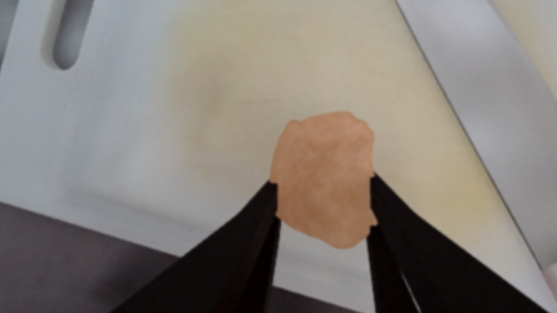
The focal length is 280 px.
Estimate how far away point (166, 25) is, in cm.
15.0
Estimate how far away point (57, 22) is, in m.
0.156
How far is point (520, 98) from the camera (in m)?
0.148
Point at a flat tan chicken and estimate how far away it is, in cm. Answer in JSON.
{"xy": [326, 187], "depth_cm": 10.5}
